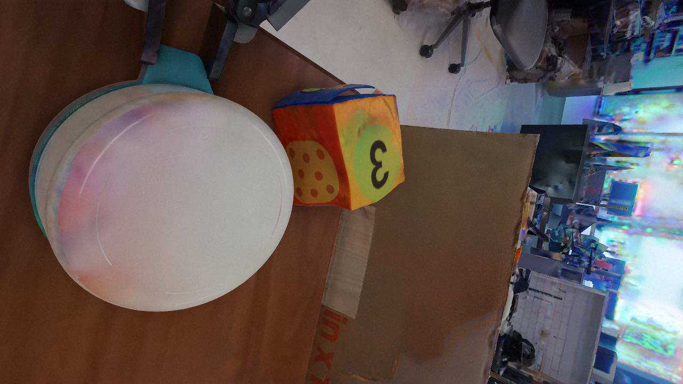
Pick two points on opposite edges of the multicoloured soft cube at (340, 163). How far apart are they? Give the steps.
True span: about 8.9 cm
Opposite edges: (332, 87), (346, 209)
Span in the image = sqrt((346 - 332)^2 + (209 - 87)^2) = 123 px
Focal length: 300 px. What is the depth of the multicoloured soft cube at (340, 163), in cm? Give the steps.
Depth = focal length * true span / span in the image = 300 * 8.9 / 123 = 21.7 cm
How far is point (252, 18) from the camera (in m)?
0.16
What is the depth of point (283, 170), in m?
0.18
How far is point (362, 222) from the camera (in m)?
0.34
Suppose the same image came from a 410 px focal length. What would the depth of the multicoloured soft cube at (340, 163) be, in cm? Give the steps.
Depth = focal length * true span / span in the image = 410 * 8.9 / 123 = 29.7 cm
